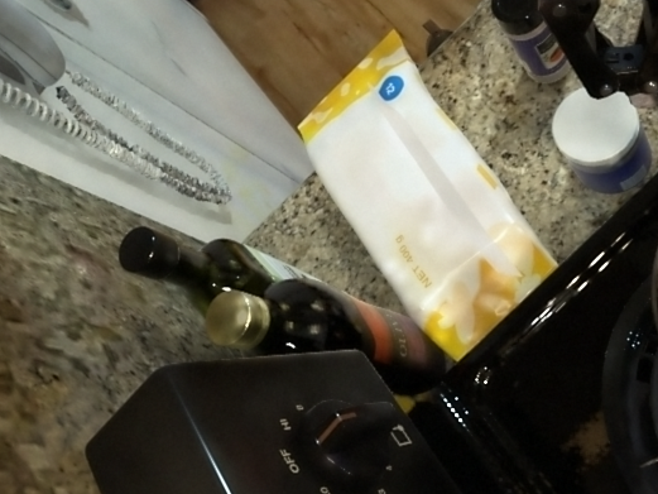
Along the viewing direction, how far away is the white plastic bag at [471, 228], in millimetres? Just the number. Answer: 592
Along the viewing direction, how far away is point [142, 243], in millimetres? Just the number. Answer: 494
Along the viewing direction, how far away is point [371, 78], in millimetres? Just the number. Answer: 731
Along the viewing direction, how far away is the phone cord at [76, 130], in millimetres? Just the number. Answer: 701
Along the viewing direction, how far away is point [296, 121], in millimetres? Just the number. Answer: 1952
